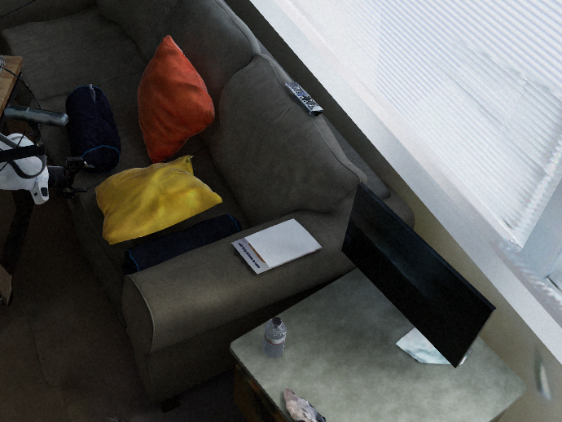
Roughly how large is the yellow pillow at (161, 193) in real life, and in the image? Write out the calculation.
Physical size ≈ 35.5 cm
Opposite edges: (103, 213), (201, 180)
Size in pixels = sqrt((201 - 103)^2 + (213 - 180)^2) = 103 px
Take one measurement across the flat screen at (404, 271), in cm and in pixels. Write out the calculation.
Physical size ≈ 47.3 cm
Opposite edges: (349, 219), (476, 338)
Size in pixels = sqrt((476 - 349)^2 + (338 - 219)^2) = 174 px
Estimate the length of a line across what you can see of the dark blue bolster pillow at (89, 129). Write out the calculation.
Physical size ≈ 20.6 cm
Opposite edges: (67, 134), (115, 124)
Size in pixels = sqrt((115 - 67)^2 + (134 - 124)^2) = 49 px
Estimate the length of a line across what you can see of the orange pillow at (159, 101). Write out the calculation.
Physical size ≈ 31.0 cm
Opposite edges: (138, 118), (198, 73)
Size in pixels = sqrt((198 - 138)^2 + (118 - 73)^2) = 75 px
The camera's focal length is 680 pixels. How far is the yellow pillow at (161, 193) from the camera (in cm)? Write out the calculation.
Depth = focal length * physical size / size in pixels = 680 * 35.5 / 103 = 234.4 cm
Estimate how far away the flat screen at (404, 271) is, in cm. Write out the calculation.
Depth = focal length * physical size / size in pixels = 680 * 47.3 / 174 = 184.9 cm
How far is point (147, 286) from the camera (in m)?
1.96
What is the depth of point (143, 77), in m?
2.70
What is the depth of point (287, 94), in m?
2.34
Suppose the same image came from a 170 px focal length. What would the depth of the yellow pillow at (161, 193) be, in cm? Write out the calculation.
Depth = focal length * physical size / size in pixels = 170 * 35.5 / 103 = 58.6 cm
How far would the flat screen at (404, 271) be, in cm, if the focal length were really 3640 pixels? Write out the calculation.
Depth = focal length * physical size / size in pixels = 3640 * 47.3 / 174 = 989.5 cm
